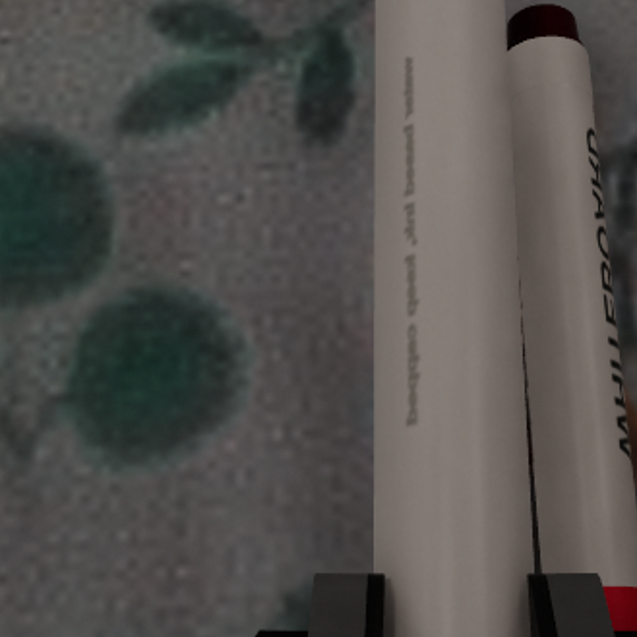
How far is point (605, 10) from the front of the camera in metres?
0.234

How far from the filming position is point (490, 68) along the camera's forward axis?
136mm

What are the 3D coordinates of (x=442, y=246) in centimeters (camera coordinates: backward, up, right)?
(-12.4, 0.7, 1.3)

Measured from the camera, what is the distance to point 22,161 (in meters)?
0.226

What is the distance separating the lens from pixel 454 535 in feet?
0.366

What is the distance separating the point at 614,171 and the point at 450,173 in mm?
103

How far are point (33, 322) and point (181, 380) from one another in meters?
0.028

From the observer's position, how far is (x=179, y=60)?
9.17 inches

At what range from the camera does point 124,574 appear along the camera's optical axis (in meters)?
0.198

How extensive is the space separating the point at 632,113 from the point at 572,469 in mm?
77

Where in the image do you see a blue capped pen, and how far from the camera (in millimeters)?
[465, 421], 116 millimeters

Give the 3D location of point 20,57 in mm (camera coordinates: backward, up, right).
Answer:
(-234, 50, -57)

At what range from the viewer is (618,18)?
23.3 cm

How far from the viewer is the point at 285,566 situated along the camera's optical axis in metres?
0.198
